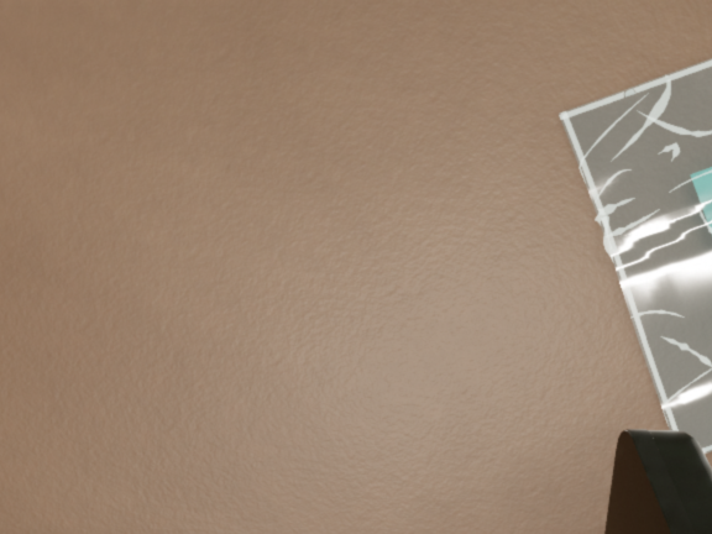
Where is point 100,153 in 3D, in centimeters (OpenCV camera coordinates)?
(-5.6, -2.5, 22.4)

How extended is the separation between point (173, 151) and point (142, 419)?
67mm

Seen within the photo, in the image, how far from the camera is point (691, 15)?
211 mm

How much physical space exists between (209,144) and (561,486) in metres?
0.119

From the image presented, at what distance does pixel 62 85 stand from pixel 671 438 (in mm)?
168

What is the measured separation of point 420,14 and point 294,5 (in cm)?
2.6

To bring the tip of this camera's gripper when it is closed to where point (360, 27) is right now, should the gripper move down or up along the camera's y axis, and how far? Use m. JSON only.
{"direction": "up", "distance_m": 0.072}

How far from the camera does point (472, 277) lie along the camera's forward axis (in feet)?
0.762

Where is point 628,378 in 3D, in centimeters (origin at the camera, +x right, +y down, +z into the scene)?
(6.4, 2.6, 24.1)

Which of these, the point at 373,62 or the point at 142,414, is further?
the point at 142,414

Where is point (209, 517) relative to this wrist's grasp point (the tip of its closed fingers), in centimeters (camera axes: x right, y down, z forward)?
(-3.2, 4.1, 15.8)

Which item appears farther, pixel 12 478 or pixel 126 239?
pixel 12 478

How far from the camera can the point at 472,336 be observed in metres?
0.238

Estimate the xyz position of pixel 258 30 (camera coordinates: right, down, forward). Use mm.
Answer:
(-20, -49, 214)

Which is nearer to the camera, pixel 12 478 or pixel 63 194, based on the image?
pixel 63 194

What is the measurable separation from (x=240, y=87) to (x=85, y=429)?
0.092 metres

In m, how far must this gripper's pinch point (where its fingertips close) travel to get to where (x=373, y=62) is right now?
0.135

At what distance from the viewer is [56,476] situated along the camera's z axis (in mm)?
253

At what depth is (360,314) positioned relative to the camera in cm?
23.6

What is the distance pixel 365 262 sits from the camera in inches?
9.12

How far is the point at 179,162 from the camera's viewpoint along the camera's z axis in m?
0.224

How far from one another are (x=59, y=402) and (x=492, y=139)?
4.70 inches

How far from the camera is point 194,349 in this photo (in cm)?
24.0

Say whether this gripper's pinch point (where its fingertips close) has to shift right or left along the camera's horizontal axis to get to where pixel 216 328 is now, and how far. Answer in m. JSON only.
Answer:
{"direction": "left", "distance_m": 0.028}

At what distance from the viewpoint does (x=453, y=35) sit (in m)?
0.213
